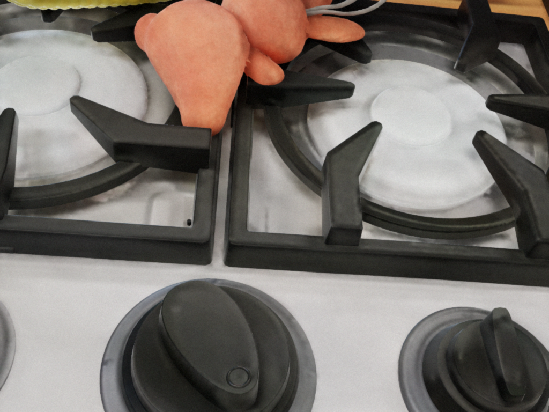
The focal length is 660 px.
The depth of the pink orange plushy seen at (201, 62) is 22 cm.
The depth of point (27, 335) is 19 cm.
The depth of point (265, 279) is 21 cm.
